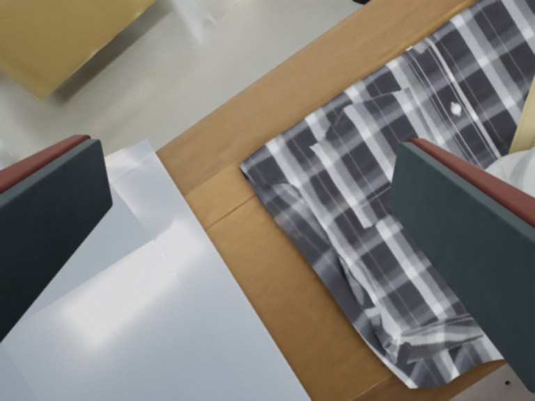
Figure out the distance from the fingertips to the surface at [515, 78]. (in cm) 38.1 cm
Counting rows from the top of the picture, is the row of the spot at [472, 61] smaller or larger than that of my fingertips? Smaller
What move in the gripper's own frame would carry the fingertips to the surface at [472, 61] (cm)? Right 22.9 cm / up 0.8 cm / forward 27.9 cm
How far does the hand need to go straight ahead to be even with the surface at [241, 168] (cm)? 24.9 cm
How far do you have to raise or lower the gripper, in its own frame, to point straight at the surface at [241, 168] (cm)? Down 9.6 cm
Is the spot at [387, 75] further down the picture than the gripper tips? No
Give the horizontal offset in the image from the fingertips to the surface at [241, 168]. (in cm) Left 1.5 cm
